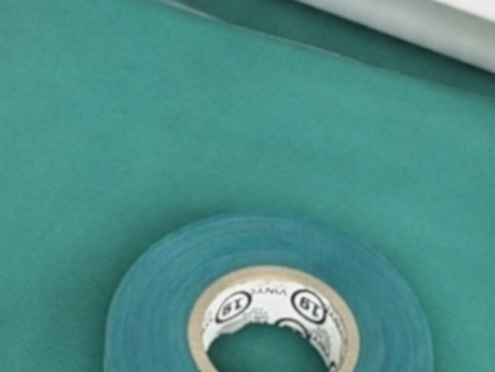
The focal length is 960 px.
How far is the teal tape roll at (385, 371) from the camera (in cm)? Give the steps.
Real size ≈ 7.1 cm
Edges: (104, 369), (433, 369)
Size in pixels = 433 − 104 = 329 px
Distance from the camera = focal length × real size / size in pixels = 960 × 7.1 / 329 = 20.7 cm
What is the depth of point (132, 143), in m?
0.269
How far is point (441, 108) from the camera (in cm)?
31.0
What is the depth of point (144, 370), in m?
0.200
